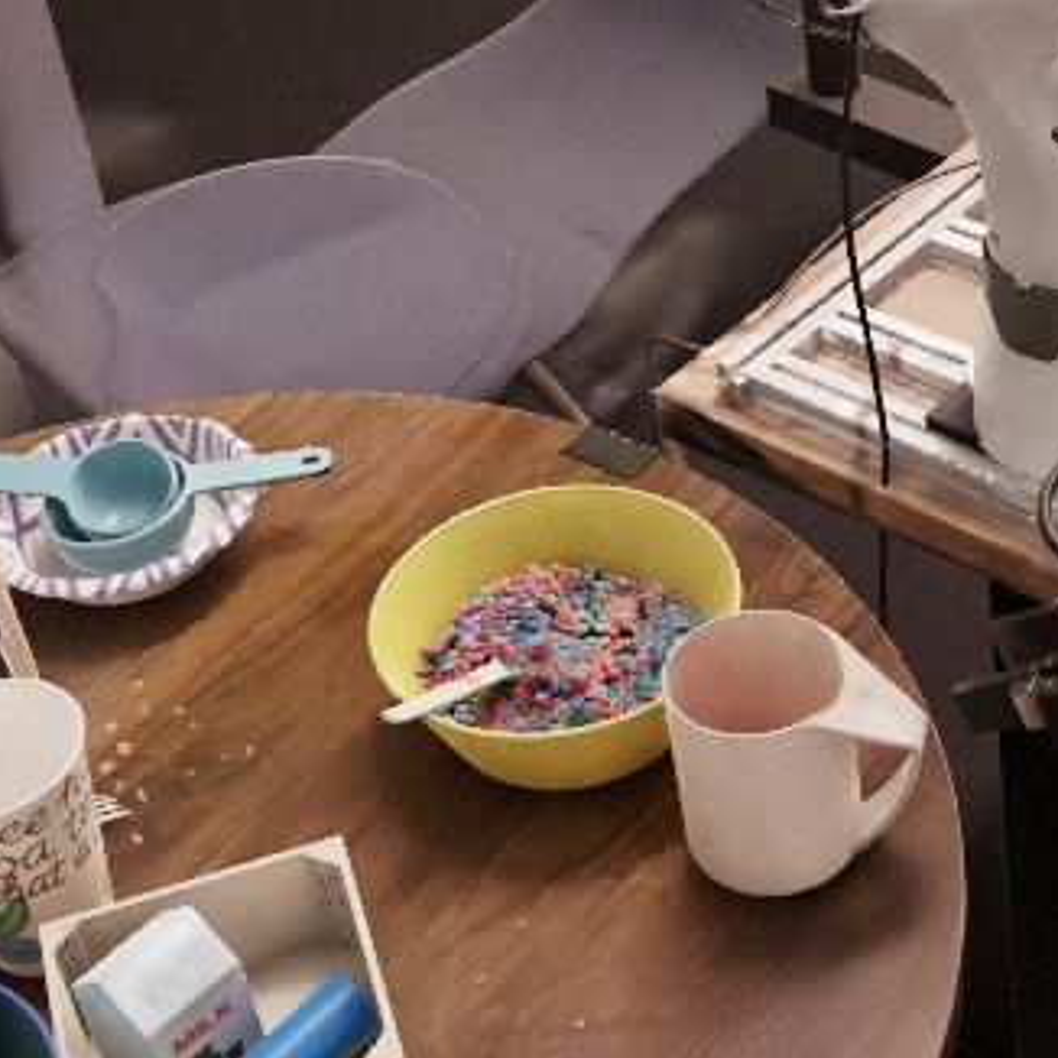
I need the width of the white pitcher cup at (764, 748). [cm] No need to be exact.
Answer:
11 cm
